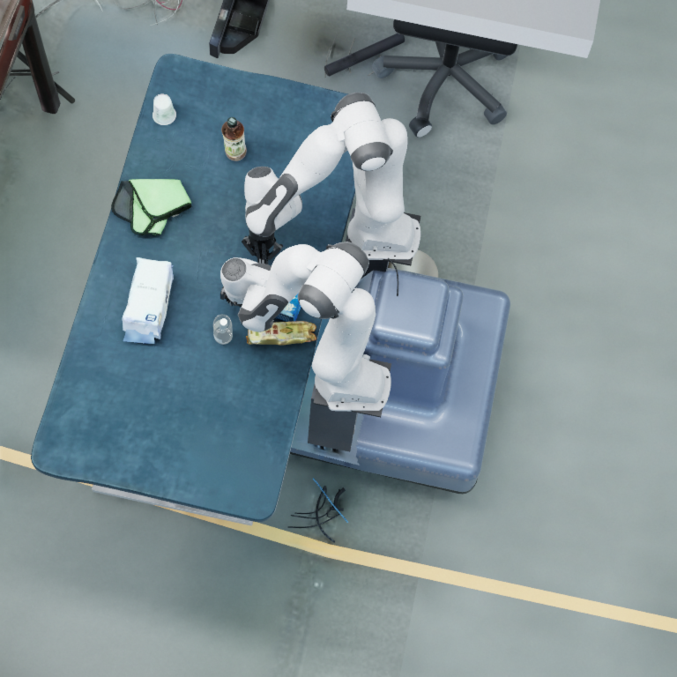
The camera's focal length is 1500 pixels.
> Please compute the straight-line distance between the surface at 264,353 and the swivel chair at 446,52. Answer in meters. Round it. Answer in a sentence.
They're about 1.6 m apart.
> Please compute the straight-line distance between the white wipes pack at 144,325 and the white paper cup at 168,114. Answer in meters. Round it. Answer in a sentence.
They're about 0.7 m apart.
> Please compute the straight-line distance between the brown drink bottle at 234,151 and the yellow snack pack at 281,329. Answer in meters. Round it. Answer in a sentence.
They're about 0.6 m apart.
> Please compute the straight-line distance between the surface at 145,331 and the surface at 353,673. Answer in meters. Round it. Answer in a sentence.
They're about 1.3 m apart.
> Please compute the straight-line distance between the surface at 85,242 and the surface at 211,452. Answer in meters. Round it. Answer in a sentence.
They're about 1.4 m apart.
